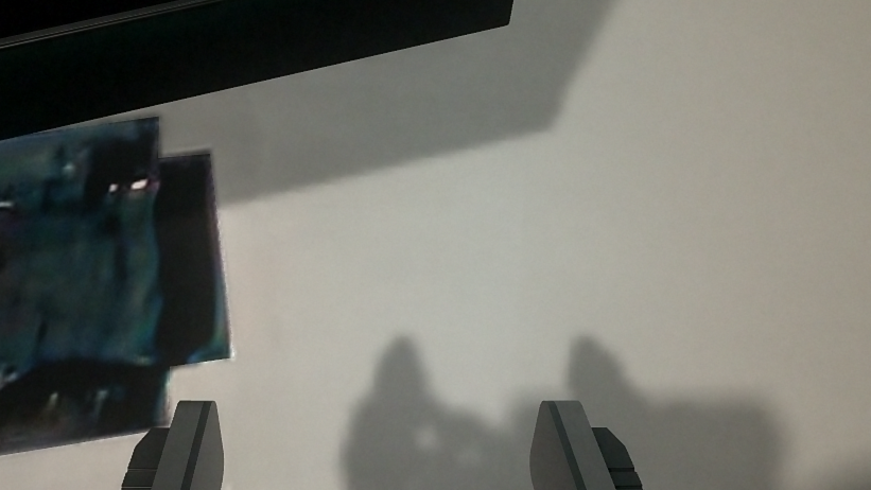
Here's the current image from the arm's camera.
teleop check: sideways distance from claw to pixel (243, 23)? Report lengths in metres.

0.030 m left

How much more must the gripper move forward for its fingers to be level with pixel (243, 23)? Report lengths in metres.

about 0.062 m

How far does the hand have to reach forward to get level with pixel (68, 121)? Report lengths in metres.

about 0.060 m

